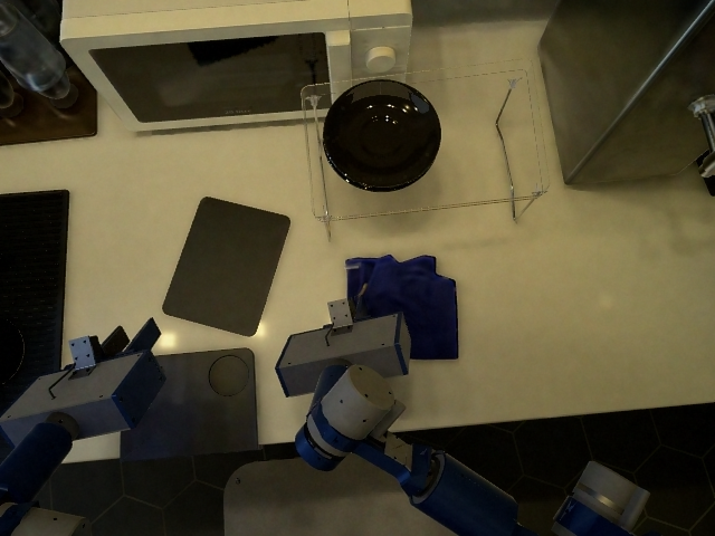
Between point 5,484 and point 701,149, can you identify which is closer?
point 5,484

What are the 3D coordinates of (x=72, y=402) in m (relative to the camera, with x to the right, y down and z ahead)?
(-0.292, 0.138, 0.618)

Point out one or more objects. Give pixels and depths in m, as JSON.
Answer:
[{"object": "glass", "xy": [31, 64], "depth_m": 0.869}, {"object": "dark rectangular mat", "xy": [200, 285], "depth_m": 0.925}]

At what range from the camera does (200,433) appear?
860mm

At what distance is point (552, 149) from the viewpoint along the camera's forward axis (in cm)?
98.2

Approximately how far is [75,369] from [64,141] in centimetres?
47.6

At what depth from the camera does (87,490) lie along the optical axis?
1.694 meters

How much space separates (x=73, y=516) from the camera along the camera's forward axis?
1.683ft

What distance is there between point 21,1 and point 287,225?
19.45 inches

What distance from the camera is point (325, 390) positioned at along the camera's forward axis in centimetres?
63.8

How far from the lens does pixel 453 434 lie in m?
1.725

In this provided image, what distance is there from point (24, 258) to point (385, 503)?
0.880 meters

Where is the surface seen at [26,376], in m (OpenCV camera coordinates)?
(-0.487, 0.160, 0.889)

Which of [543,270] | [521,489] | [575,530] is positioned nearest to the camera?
[575,530]

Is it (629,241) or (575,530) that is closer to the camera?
(575,530)

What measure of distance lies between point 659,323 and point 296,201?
0.584 meters

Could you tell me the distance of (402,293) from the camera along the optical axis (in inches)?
35.72

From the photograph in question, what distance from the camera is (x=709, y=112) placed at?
0.715 metres
